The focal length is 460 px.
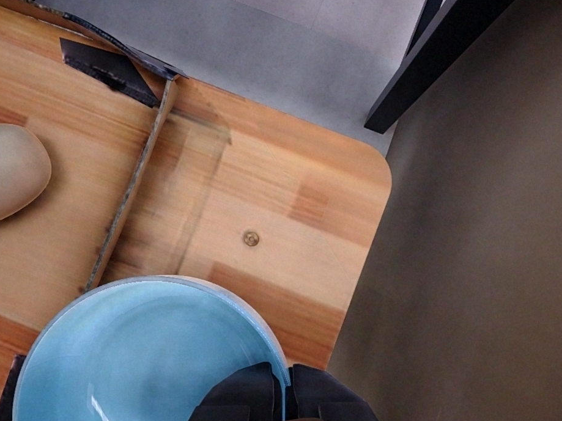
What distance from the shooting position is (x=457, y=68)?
49.3 cm

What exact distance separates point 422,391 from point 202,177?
20.0 cm

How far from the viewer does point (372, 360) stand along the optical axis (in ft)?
1.40

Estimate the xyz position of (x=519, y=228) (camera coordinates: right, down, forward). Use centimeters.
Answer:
(12.7, 1.0, 24.6)

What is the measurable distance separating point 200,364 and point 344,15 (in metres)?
0.74

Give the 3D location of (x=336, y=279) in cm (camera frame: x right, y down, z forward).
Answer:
(2.5, 3.1, 21.0)

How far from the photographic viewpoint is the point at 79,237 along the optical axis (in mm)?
211

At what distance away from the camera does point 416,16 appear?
0.77 metres

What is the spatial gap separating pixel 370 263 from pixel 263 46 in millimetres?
409

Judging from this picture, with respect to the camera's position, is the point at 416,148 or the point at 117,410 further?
the point at 416,148

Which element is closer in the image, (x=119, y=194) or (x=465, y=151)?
(x=119, y=194)

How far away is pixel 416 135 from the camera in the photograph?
0.57 m

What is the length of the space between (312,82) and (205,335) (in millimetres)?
668

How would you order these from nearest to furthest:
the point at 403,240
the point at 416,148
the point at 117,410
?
1. the point at 117,410
2. the point at 403,240
3. the point at 416,148

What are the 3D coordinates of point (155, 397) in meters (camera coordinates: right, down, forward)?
(-0.039, 0.058, 0.143)

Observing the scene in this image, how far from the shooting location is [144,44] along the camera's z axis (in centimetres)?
76.0

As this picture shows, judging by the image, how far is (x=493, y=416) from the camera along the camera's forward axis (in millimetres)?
211

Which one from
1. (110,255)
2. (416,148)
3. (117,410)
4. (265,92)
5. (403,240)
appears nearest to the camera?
(117,410)

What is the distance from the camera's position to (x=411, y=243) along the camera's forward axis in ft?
1.43

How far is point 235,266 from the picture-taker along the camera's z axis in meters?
0.21

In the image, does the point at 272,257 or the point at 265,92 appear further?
the point at 265,92

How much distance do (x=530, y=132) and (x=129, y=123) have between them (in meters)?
0.23

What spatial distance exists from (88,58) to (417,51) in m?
0.35
